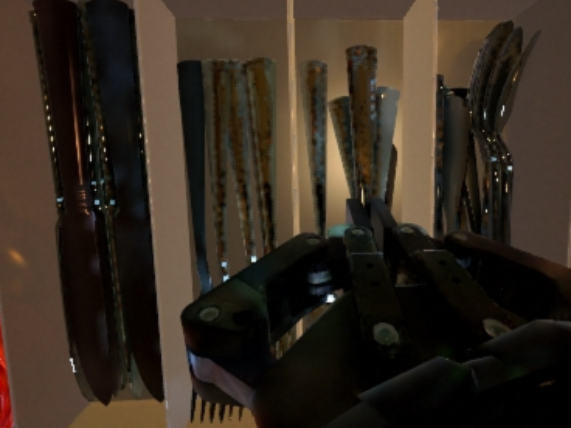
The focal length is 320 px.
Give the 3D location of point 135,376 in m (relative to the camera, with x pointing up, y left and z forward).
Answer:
(-0.099, 0.088, 0.211)

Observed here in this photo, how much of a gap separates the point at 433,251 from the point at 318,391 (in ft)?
0.189

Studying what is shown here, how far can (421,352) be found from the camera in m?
0.072

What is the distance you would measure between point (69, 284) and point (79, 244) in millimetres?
25

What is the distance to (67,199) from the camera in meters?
0.191

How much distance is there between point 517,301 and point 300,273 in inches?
3.12

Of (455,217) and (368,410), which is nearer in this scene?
(368,410)

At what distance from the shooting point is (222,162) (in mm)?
194

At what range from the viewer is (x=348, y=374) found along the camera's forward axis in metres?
0.069

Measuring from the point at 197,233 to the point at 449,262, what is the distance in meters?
0.144

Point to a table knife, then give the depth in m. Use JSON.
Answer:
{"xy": [58, 183], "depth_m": 0.195}

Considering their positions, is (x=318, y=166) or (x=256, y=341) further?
(x=318, y=166)

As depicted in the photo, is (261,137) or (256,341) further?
(261,137)

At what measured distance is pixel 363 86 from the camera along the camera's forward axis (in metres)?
0.159

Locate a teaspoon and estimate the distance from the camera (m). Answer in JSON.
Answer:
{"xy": [500, 69], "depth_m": 0.174}

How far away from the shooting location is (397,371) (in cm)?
6.7

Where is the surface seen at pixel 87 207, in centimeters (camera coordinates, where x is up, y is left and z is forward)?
(0.4, 10.8, 19.2)

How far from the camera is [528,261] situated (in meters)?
0.098

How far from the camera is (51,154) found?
0.630ft
